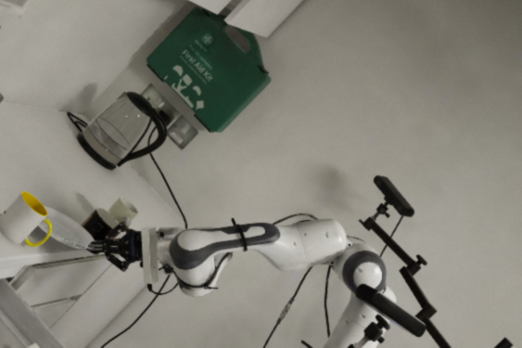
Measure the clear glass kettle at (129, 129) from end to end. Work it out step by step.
Real size ≈ 23.1 cm
Edge pixels: (100, 155), (154, 108)
Size in the image = sqrt((154 - 100)^2 + (155 - 108)^2) = 72 px
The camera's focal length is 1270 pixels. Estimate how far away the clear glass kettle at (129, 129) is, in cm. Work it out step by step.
Depth = focal length * real size / size in the image = 1270 * 23.1 / 72 = 407.5 cm
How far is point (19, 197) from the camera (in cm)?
295.8
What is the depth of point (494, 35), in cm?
398.3
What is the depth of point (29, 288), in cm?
322.4
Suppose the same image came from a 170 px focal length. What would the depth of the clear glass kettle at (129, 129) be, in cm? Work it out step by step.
Depth = focal length * real size / size in the image = 170 * 23.1 / 72 = 54.5 cm
